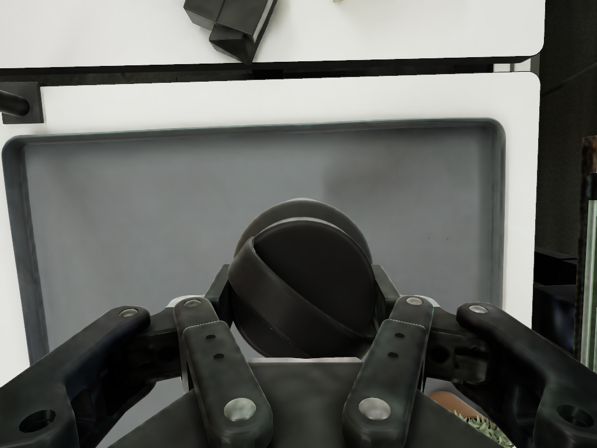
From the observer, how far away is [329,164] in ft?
1.56

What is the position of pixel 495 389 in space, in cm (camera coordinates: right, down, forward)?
(6.0, 5.1, 11.3)

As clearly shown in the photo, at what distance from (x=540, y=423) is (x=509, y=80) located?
50.7 cm

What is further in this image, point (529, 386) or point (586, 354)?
point (586, 354)

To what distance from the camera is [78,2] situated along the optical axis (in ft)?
1.50

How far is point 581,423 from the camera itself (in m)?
0.07

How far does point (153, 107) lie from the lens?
465 millimetres

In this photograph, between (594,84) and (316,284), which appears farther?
(594,84)

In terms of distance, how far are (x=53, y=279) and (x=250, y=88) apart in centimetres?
35.5

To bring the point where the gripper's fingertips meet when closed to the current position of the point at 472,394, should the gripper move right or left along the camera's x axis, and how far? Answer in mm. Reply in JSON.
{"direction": "right", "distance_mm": 51}

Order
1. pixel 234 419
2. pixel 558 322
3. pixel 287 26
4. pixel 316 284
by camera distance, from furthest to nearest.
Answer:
pixel 558 322
pixel 287 26
pixel 316 284
pixel 234 419

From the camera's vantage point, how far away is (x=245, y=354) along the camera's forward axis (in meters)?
0.50

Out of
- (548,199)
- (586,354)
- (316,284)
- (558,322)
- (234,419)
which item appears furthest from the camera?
(548,199)

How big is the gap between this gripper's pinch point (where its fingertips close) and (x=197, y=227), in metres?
0.34

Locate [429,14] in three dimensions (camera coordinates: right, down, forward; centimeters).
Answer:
(16.6, -26.6, 46.8)

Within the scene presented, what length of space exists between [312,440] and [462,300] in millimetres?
485

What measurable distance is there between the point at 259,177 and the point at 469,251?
0.964ft

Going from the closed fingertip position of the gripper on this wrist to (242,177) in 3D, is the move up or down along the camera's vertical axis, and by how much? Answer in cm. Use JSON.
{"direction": "up", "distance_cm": 8.7}

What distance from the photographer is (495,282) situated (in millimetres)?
487

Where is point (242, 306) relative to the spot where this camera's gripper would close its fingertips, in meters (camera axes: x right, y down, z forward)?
(-0.024, 0.005, -0.026)

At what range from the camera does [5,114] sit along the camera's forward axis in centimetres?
45.6

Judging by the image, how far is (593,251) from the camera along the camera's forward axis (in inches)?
20.91

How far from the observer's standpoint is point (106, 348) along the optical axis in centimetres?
9.9

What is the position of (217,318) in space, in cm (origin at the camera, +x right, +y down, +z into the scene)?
(-2.4, 2.9, 11.1)

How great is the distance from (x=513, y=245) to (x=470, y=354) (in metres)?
0.45

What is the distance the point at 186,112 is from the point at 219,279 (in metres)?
0.38

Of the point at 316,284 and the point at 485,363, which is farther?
the point at 316,284
